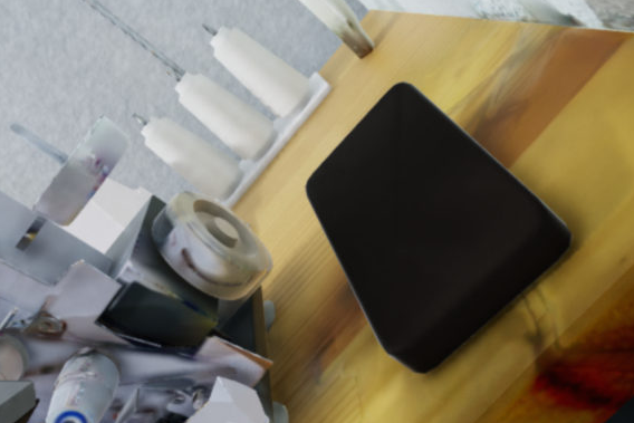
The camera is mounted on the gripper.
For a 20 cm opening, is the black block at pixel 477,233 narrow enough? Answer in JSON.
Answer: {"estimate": true}
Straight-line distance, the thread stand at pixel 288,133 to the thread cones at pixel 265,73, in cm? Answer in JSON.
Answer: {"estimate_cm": 6.5}
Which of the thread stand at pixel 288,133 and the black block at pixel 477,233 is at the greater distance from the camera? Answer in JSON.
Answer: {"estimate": "thread stand"}
